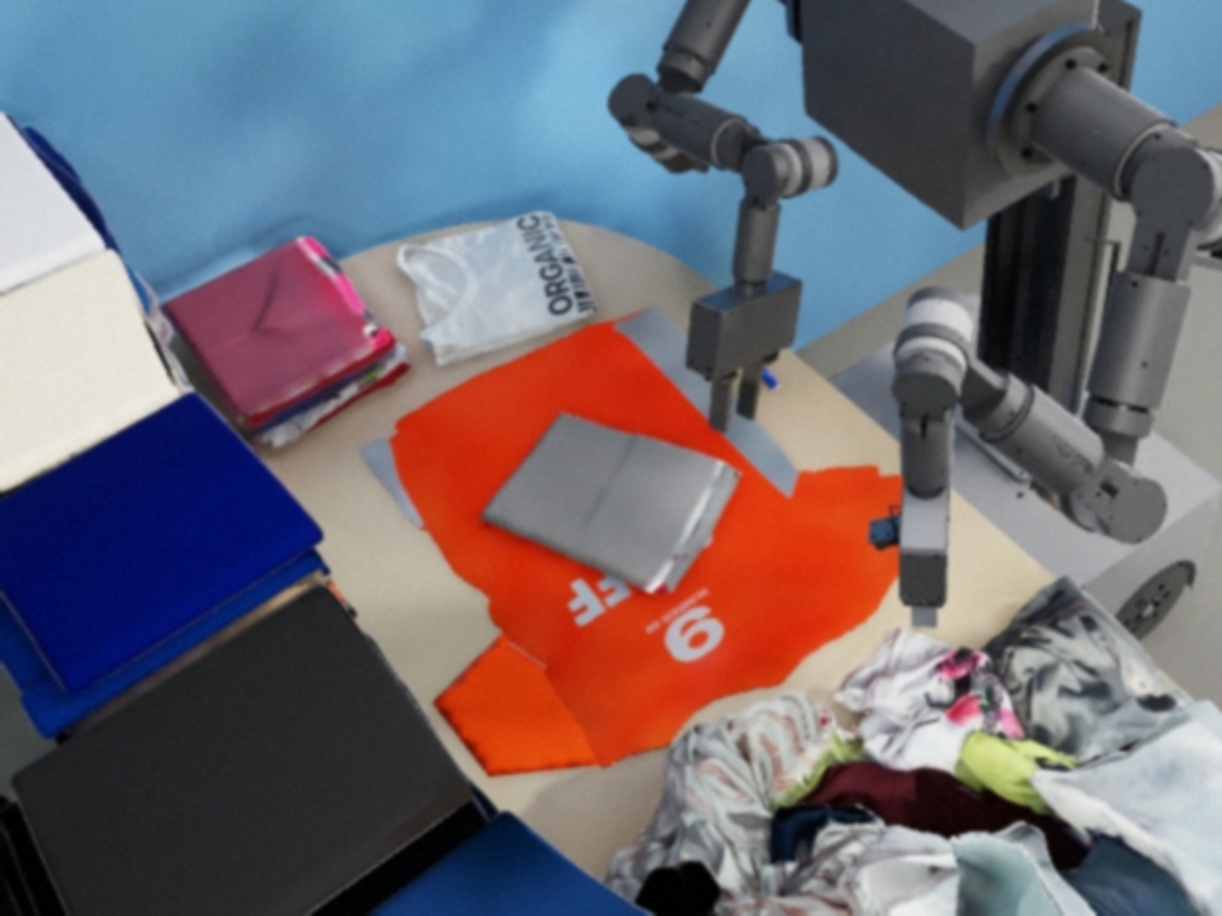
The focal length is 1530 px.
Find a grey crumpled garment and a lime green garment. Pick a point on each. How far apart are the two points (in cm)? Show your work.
Grey crumpled garment: pixel (1045, 651), depth ≈ 153.6 cm
Lime green garment: pixel (971, 767), depth ≈ 149.3 cm
Difference across the image ≈ 13.5 cm
Depth difference = 153.6 − 149.3 = 4.3 cm
Straight-line distance = √(difference across the image² + depth difference²) = √(13.5² + 4.3²) = 14.2 cm
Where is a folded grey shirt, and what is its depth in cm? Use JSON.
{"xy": [661, 505], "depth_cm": 178.0}
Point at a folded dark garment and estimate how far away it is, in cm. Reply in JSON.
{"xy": [326, 781], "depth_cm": 106.1}
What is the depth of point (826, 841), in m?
1.415
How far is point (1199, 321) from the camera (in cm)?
294.7
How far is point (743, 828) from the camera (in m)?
1.441
